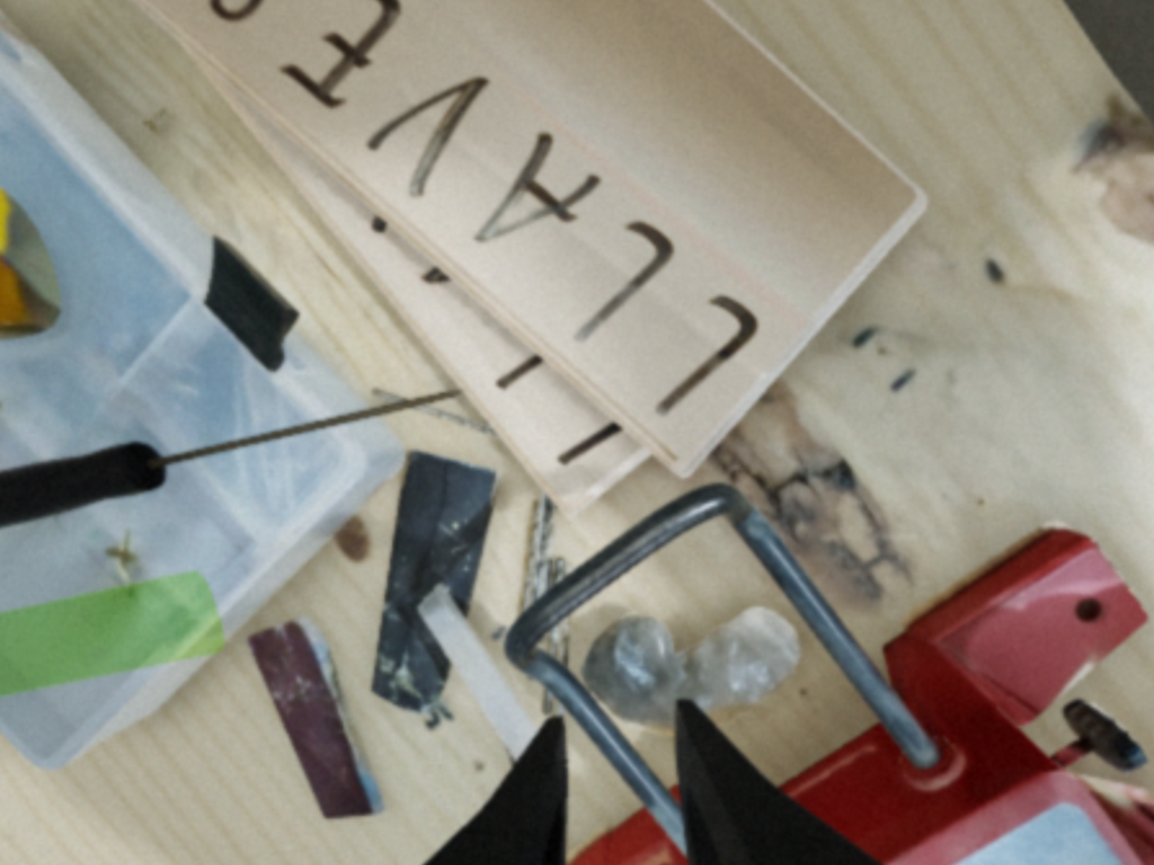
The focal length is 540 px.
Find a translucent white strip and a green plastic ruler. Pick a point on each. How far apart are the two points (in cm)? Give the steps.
Translucent white strip: pixel (447, 631), depth ≈ 23.8 cm
Green plastic ruler: pixel (73, 641), depth ≈ 21.7 cm
Difference in the image plane ≈ 14.3 cm
Depth difference = 23.8 - 21.7 = 2.1 cm
Straight-line distance = √(difference in the image plane² + depth difference²) = √(14.3² + 2.1²) = 14.5 cm
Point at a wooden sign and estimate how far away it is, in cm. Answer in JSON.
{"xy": [520, 71], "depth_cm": 18.7}
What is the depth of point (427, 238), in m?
0.196
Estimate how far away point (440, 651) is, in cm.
24.6
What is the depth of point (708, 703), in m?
0.219
